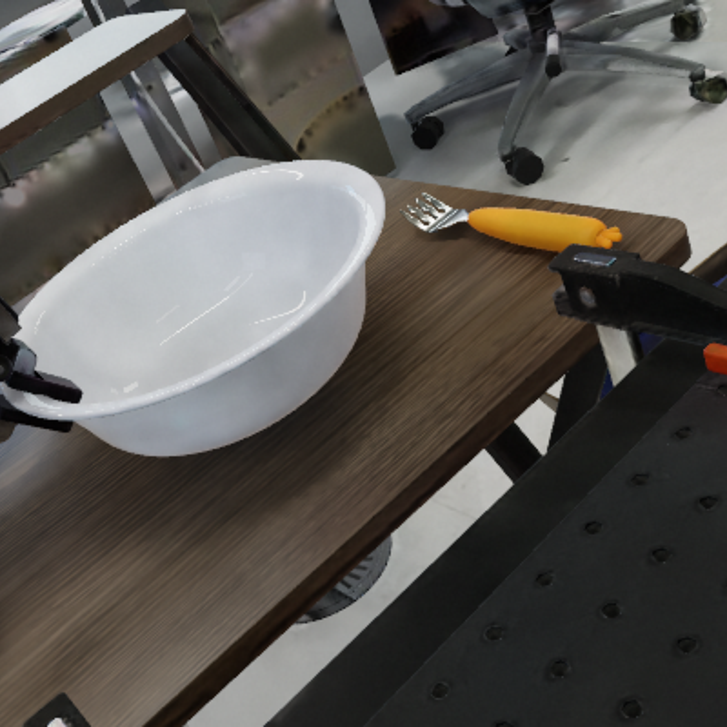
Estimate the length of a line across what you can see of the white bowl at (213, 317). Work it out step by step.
Actual size ≈ 18.0 cm
Edge pixels: (23, 410), (381, 231)
Apparent size = √((381 - 23)² + (410 - 231)²) = 400 px
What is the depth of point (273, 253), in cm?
61.1
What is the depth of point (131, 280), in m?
0.619
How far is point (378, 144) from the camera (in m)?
2.361
